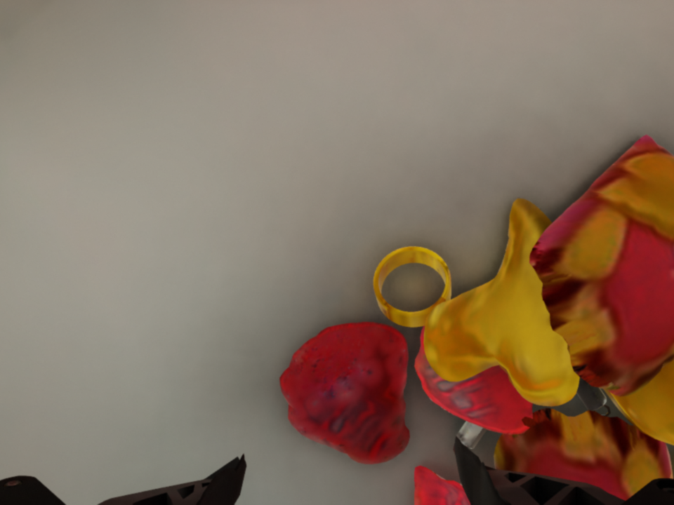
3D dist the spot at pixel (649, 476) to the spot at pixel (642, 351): 0.04m
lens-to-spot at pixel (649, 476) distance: 0.20m
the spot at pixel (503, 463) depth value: 0.21m
